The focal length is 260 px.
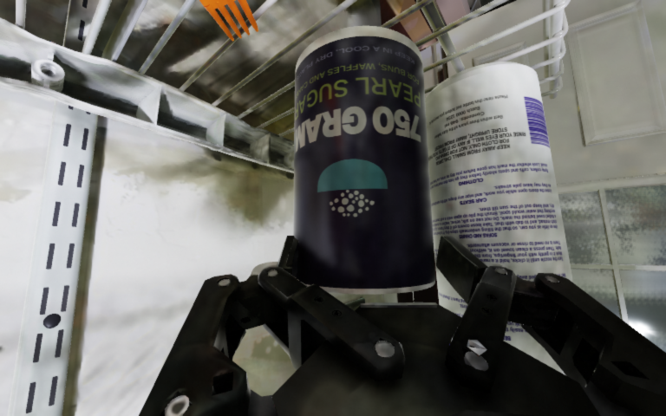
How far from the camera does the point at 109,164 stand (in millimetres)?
238

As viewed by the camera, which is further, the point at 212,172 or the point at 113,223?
the point at 212,172

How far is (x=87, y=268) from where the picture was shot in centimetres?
21.8

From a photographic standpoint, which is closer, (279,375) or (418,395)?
(418,395)

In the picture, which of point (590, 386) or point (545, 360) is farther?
point (545, 360)

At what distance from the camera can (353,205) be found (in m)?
0.124

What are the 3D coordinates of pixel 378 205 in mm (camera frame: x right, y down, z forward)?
(22, -1, 123)

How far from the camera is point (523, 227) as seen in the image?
0.150m

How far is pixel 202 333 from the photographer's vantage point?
3.05 inches

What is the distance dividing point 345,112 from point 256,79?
1.025 feet

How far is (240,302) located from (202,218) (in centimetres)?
22.8

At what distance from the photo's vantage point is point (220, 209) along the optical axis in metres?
0.316

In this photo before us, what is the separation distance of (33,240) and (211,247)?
0.137 meters

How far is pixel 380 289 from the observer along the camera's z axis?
4.66 inches

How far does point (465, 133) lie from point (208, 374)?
0.182m

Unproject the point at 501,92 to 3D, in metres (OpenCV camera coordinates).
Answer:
(0.107, -0.073, 0.163)

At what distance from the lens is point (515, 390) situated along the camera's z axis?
0.214 feet
